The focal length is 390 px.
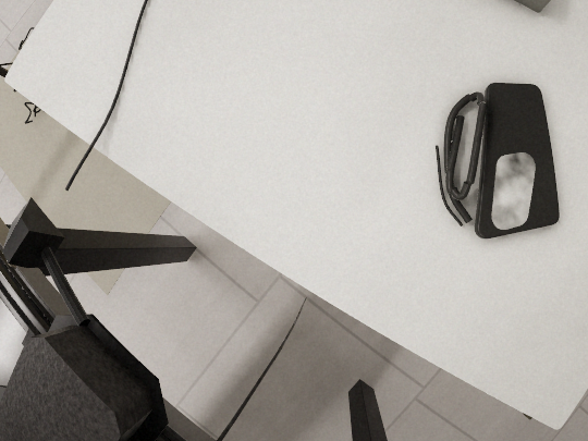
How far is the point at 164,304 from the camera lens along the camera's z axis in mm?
1024

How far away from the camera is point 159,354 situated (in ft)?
3.337

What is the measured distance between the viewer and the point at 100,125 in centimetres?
29.8

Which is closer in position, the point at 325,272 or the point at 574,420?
the point at 325,272

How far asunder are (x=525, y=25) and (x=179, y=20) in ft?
0.993

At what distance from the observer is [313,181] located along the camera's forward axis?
0.902 feet

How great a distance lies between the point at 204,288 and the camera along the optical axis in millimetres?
1014

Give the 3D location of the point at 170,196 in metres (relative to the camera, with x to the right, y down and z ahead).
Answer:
(-0.095, -0.019, 0.286)

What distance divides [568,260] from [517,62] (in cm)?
16.9

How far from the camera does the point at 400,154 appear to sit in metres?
0.269

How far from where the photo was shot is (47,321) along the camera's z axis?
270mm

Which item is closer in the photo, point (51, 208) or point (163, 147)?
point (163, 147)

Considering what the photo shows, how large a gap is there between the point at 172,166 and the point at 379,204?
6.26 inches

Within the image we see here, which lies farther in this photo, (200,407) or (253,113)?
(200,407)

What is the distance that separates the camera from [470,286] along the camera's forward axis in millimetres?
258

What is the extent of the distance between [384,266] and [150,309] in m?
0.924

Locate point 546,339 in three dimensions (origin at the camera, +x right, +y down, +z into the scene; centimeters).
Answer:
(19.8, 9.3, 24.7)

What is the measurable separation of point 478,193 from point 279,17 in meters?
0.210

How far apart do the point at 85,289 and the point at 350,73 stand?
1.084 meters

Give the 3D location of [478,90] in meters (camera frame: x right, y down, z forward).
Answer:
(0.142, -0.104, 0.266)

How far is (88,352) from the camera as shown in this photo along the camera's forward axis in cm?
20.9
